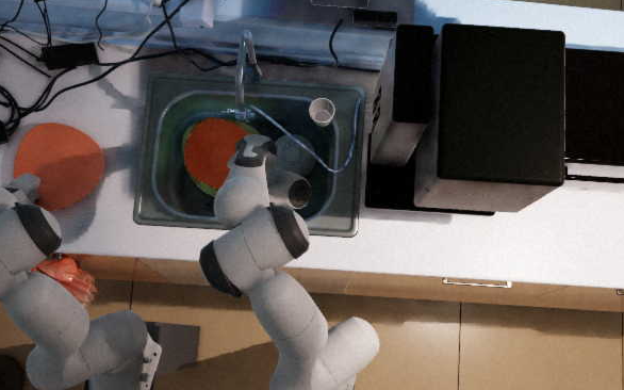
### The orange plate near (x=77, y=165) to the tall black box near (x=456, y=90), how far?
3.5 feet

### Estimate the distance from the camera to pixel (x=151, y=306).
9.6 feet

### Can you see whether the orange plate near (x=77, y=165) or the tall black box near (x=456, y=90) is farther from the camera?
the orange plate

### What's the camera's distance to pixel (x=117, y=201)?
6.9 feet

### Now find how far pixel (x=7, y=201) is from pixel (x=117, y=201).
1.8 feet

### please estimate depth for pixel (x=7, y=201)
5.1 feet

